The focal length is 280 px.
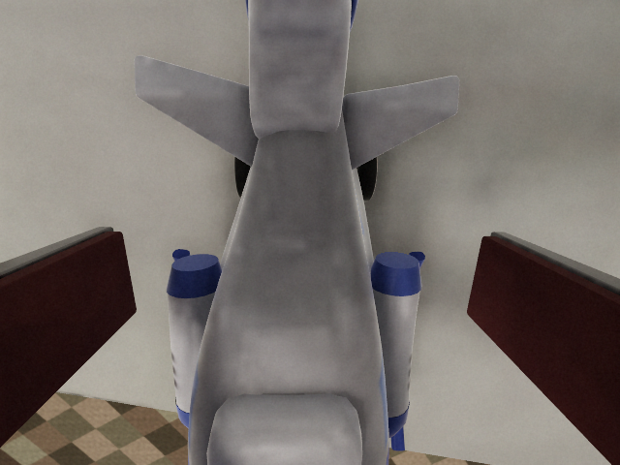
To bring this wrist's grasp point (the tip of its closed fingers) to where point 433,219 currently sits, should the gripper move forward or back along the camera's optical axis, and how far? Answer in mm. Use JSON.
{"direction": "forward", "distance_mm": 57}

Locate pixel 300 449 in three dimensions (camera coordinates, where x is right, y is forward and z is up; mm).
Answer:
(-2, 49, -37)

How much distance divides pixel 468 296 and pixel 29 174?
21.2 cm

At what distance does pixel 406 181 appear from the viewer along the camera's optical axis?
0.127 metres

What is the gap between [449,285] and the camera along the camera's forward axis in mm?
143

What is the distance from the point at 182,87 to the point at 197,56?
6.3 cm

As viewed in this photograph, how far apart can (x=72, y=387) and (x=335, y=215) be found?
18.9cm

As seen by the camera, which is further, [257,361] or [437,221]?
[437,221]

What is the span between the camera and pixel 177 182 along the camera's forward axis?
125 millimetres

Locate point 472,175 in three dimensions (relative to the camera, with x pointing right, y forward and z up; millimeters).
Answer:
(73, 127, 25)

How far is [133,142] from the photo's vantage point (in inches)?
4.74

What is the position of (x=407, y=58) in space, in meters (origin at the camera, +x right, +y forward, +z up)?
(0.039, 0.113, 0.069)

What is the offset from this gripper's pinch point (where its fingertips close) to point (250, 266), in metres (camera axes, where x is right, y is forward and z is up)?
(-0.012, -0.014, 0.004)

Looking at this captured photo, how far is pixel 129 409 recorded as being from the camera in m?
1.258

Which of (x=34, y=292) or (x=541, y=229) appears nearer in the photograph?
(x=34, y=292)

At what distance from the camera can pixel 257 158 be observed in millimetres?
65

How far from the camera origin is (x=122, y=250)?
0.071m

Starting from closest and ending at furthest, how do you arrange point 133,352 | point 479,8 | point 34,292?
point 34,292, point 479,8, point 133,352

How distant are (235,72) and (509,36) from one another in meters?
0.109

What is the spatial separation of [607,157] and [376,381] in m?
0.150

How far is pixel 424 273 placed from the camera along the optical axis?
0.462 feet

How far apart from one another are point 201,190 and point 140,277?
5.5cm

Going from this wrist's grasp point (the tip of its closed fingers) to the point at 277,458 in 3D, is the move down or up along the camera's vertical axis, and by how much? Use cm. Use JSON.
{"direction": "down", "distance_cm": 2.8}

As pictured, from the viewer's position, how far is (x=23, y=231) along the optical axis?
0.131 m

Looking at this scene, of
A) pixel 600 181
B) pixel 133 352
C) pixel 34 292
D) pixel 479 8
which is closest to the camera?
pixel 34 292

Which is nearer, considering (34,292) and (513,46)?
(34,292)

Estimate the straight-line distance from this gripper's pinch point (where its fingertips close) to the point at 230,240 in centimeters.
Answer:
2.7
